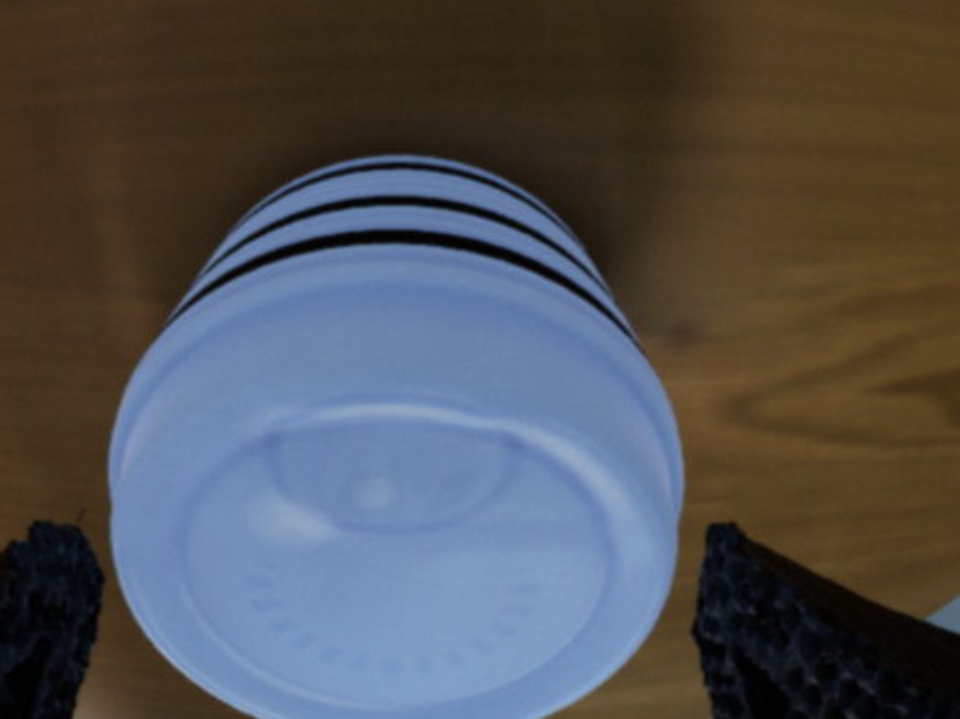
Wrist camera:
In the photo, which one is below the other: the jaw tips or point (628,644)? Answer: Point (628,644).
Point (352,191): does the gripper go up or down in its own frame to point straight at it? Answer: Up.
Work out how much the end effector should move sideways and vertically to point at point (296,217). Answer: 1.3 cm left, 4.7 cm up.
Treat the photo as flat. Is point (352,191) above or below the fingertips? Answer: Above.
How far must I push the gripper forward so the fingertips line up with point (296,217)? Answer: 2.0 cm.
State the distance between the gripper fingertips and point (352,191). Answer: 5.6 cm.
